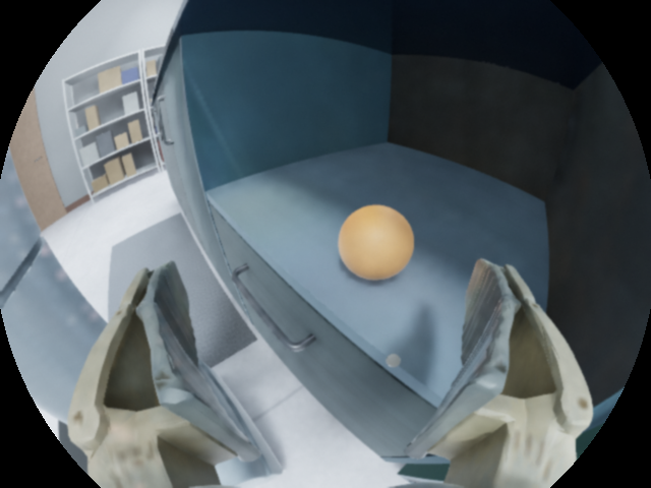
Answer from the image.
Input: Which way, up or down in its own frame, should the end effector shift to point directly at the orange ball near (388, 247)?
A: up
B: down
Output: B
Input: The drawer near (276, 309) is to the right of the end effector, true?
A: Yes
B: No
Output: B
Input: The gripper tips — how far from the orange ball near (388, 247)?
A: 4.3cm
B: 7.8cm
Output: B
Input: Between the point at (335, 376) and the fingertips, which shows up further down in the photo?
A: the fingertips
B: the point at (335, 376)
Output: B
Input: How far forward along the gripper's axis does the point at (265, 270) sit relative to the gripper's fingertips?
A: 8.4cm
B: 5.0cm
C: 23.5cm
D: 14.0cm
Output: D
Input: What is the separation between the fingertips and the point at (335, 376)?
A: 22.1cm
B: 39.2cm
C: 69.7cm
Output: A
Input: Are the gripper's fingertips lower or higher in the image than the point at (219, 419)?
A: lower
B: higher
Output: B
